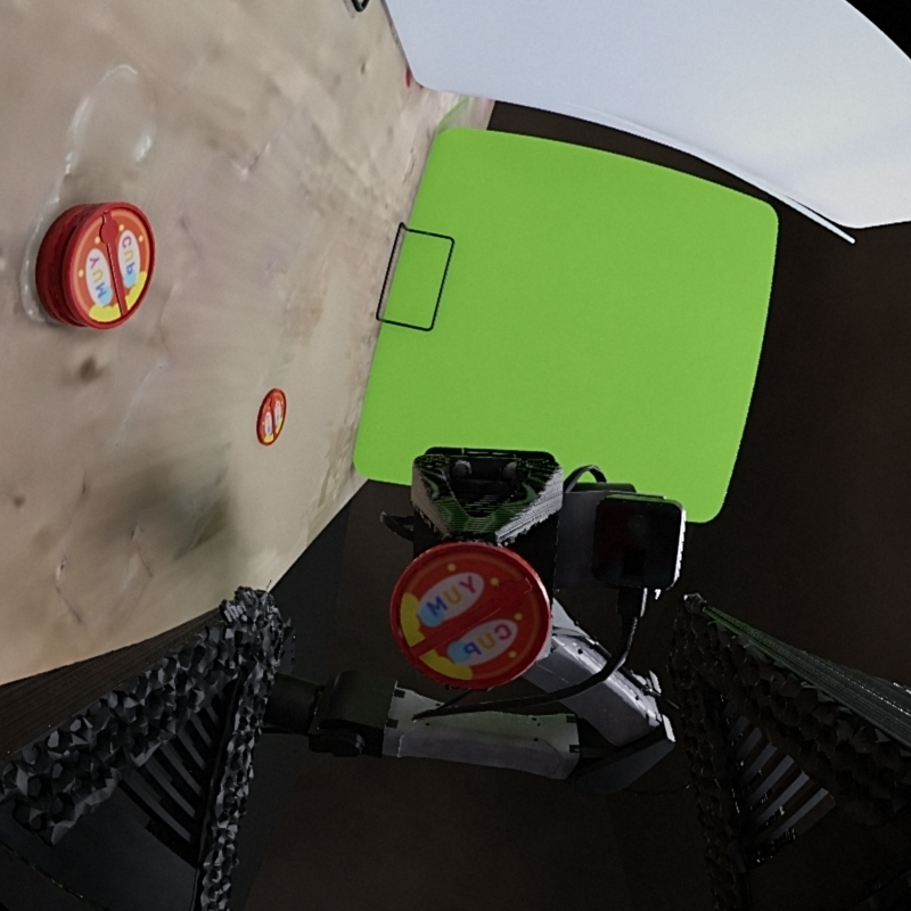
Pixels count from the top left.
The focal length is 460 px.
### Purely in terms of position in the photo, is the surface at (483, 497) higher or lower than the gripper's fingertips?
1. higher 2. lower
1

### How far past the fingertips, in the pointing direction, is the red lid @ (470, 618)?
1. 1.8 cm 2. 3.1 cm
2

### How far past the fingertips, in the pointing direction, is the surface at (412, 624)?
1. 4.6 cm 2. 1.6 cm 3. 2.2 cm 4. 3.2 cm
4

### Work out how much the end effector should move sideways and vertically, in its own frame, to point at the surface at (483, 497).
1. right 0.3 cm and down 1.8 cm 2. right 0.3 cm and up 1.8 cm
1

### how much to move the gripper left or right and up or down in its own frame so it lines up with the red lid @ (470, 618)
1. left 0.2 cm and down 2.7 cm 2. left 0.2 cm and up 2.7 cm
1

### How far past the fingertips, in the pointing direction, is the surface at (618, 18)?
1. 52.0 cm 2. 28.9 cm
2

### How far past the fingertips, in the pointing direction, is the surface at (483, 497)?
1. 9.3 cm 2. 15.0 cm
1

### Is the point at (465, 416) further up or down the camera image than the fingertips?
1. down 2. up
2

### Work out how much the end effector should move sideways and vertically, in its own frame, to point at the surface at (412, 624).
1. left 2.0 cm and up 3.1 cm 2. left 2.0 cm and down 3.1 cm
2

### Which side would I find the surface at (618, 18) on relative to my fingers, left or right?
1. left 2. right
2

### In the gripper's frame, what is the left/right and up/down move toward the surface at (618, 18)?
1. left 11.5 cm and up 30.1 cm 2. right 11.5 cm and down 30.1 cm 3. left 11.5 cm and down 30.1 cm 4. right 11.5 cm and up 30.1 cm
4

